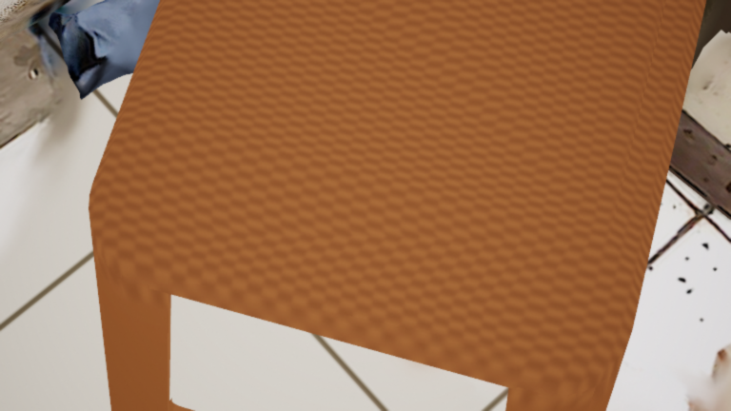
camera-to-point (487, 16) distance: 80.0 centimeters.
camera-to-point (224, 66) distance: 78.6 centimeters.
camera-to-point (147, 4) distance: 128.3 centimeters.
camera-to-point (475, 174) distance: 76.8 centimeters.
